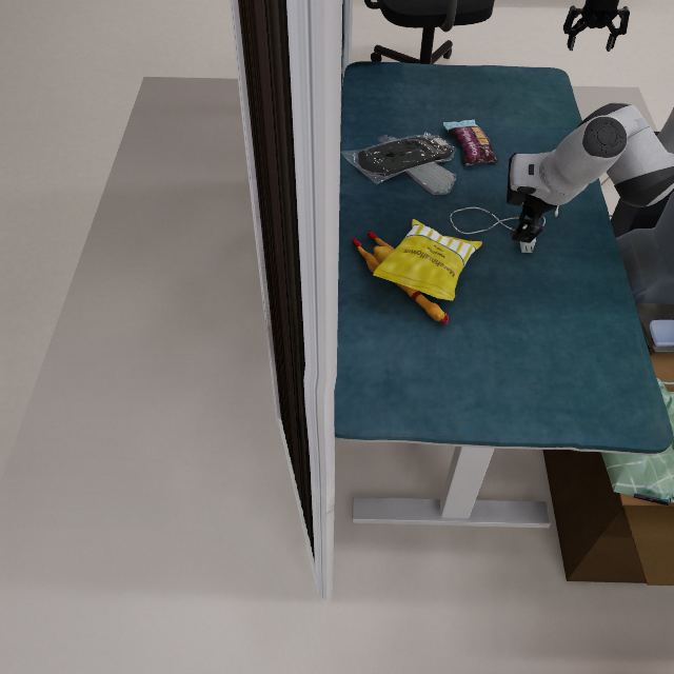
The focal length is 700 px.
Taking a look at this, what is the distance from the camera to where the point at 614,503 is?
158.8cm

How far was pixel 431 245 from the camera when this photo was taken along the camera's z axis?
5.419ft

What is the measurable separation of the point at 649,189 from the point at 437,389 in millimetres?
567

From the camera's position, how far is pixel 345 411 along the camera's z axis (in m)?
1.45

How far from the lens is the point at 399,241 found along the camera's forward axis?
69.47 inches

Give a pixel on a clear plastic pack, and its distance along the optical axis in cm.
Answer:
(427,177), 189.0 cm

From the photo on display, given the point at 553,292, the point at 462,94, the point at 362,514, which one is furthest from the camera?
the point at 462,94

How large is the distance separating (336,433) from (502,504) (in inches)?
32.00

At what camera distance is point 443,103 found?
2141 millimetres

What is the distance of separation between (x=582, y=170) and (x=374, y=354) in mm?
594

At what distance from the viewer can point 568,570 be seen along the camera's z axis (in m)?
1.90

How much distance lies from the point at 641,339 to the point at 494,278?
356 mm

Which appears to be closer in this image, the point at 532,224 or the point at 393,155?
the point at 532,224

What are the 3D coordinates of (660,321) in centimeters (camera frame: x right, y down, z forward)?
(83.5, -3.9, 181.7)

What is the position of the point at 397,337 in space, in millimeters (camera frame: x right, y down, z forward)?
(135, 1, 1573)

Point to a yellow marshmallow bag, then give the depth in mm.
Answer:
(429, 274), 1611 mm

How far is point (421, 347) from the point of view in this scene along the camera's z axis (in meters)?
1.56

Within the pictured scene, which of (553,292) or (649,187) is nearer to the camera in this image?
(649,187)

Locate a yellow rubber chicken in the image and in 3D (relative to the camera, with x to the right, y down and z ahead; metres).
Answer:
[376,259], at (0.094, -0.184, 1.676)

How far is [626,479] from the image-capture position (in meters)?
1.56
